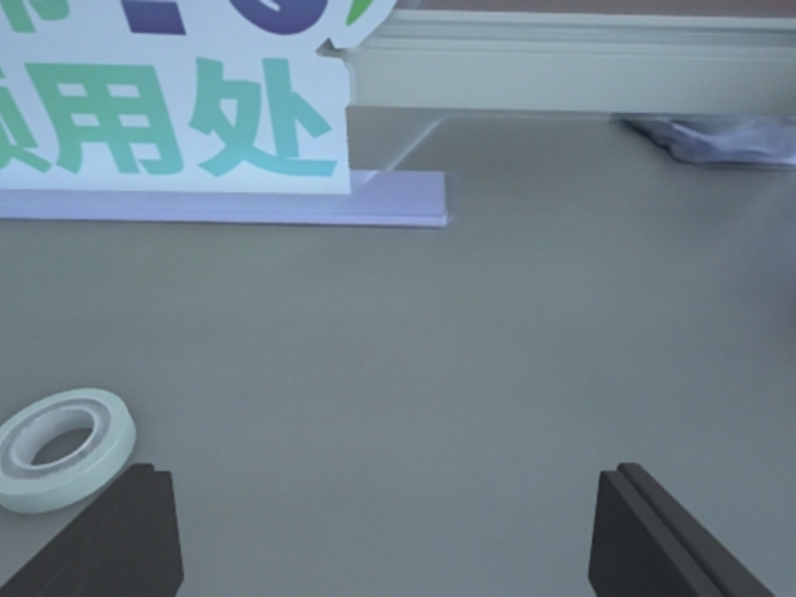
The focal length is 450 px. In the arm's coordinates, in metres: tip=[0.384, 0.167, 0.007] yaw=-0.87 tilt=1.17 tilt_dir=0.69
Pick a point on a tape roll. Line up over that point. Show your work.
Tape roll: pixel (14, 476)
Where the gripper would land: below the picture
Gap right in the picture ≈ -0.134 m
Gap up in the picture ≈ 0.054 m
Picture right, in the arm's axes = (cos(yaw), sin(yaw)) = (cos(-0.87), sin(-0.87)) = (0.645, -0.764)
Picture up, in the arm's axes = (-sin(yaw), cos(yaw)) = (0.764, 0.645)
Move = gap right * picture right + gap up * picture up = -0.134 * (0.645, -0.764) + 0.054 * (0.764, 0.645) = (-0.045, 0.137) m
Goal = tip + move = (0.384, 0.167) + (-0.045, 0.137) = (0.339, 0.304) m
Distance to move = sqrt((-0.045)^2 + 0.137^2) = 0.144 m
Lined up before the move (within 0.02 m)? 0.144 >= 0.02, so no
